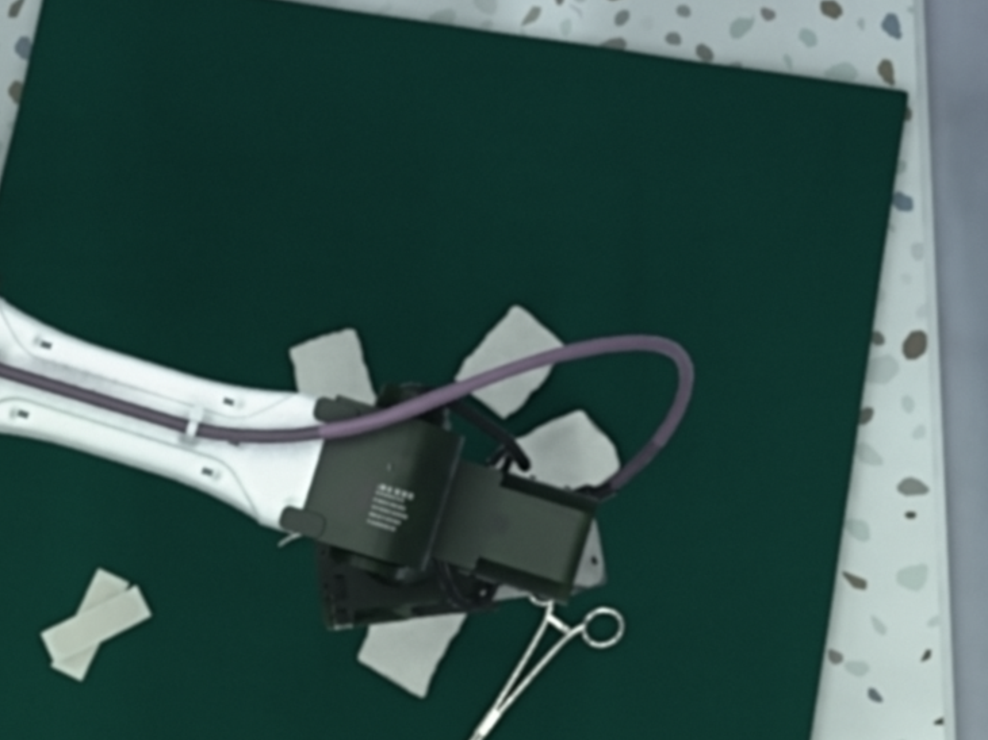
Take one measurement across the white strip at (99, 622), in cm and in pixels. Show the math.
Actual size: about 7.1 cm
Endpoints: (48, 648), (143, 601)
Size in pixels = sqrt((143 - 48)^2 + (648 - 601)^2) = 106 px
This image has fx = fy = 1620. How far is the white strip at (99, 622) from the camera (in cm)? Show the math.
Distance from the camera = focal length * actual size / size in pixels = 1620 * 7.1 / 106 = 108.5 cm
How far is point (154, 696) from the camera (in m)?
1.090
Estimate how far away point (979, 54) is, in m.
0.990
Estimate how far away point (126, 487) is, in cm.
110.4
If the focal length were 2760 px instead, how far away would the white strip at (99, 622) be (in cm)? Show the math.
Distance from the camera = focal length * actual size / size in pixels = 2760 * 7.1 / 106 = 184.9 cm
